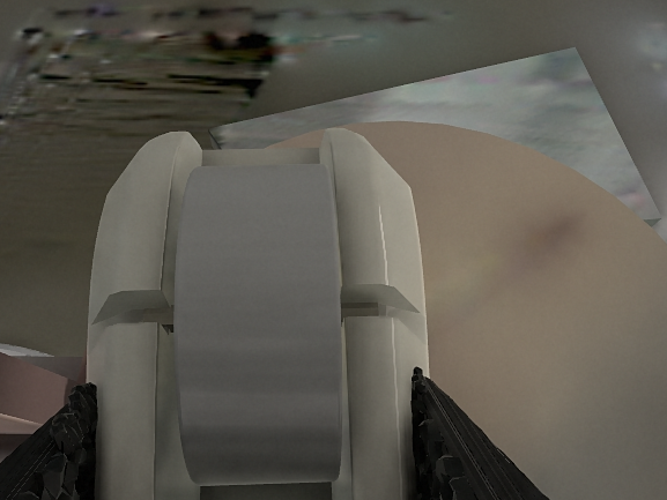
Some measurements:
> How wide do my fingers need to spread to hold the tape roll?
18 mm.
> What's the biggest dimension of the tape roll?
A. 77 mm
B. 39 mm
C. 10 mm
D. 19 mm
B.
